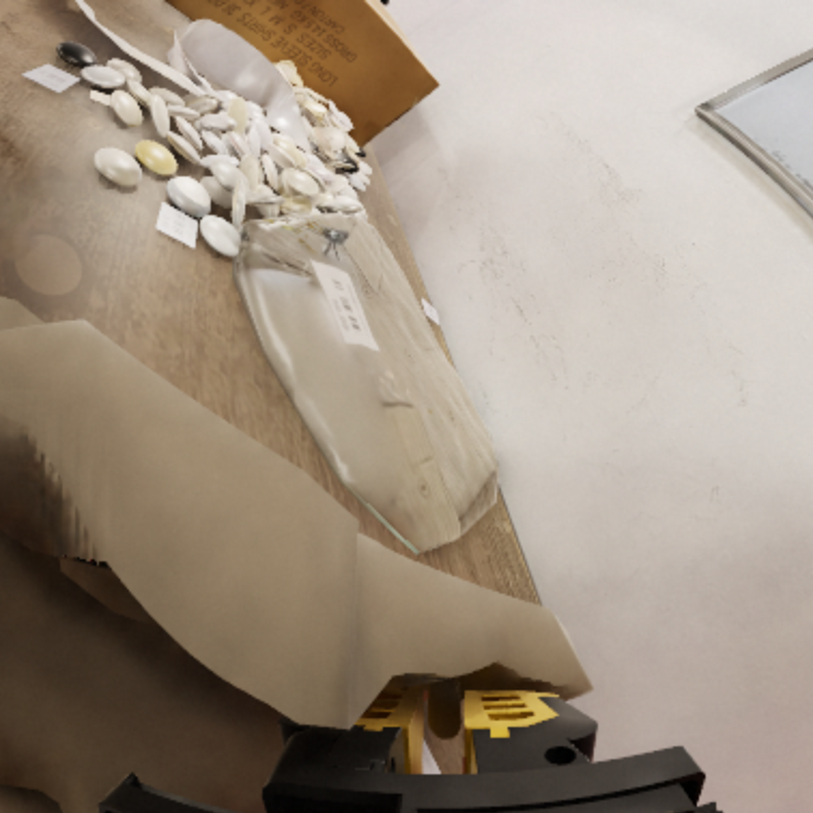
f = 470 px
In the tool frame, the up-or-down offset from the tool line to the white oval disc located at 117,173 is 26.3 cm up.
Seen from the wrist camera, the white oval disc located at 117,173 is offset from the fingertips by 22.3 cm to the left.
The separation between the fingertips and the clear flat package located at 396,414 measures 25.8 cm.
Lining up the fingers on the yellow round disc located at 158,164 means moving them 22.1 cm to the left and 29.3 cm up.
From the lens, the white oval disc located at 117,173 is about 22.9 cm away.
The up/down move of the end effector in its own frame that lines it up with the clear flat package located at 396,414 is 11.0 cm up.
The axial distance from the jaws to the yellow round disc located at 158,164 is 11.8 cm.
